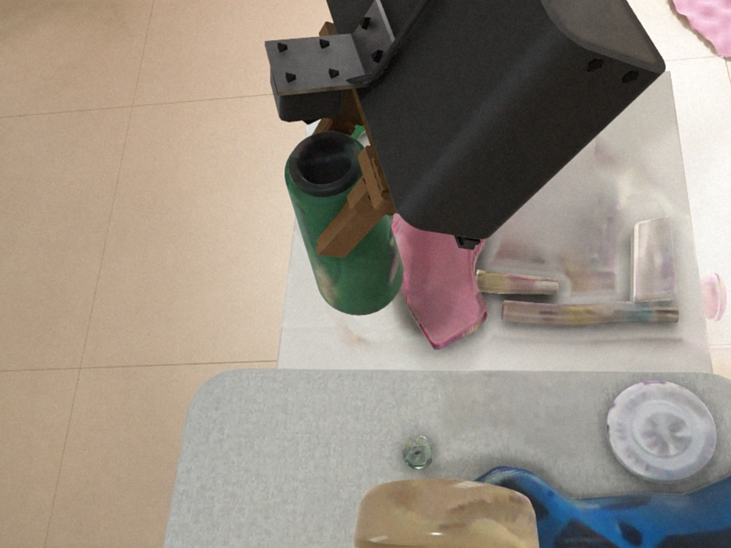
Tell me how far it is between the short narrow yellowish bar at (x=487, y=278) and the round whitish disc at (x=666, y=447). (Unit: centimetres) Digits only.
18.7
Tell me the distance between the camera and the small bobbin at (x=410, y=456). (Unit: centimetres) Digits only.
55.7
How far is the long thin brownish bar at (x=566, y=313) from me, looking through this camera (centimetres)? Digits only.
63.2
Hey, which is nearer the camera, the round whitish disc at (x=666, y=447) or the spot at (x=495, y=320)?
round whitish disc at (x=666, y=447)
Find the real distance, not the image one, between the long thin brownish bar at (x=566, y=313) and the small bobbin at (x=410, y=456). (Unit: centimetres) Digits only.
17.1
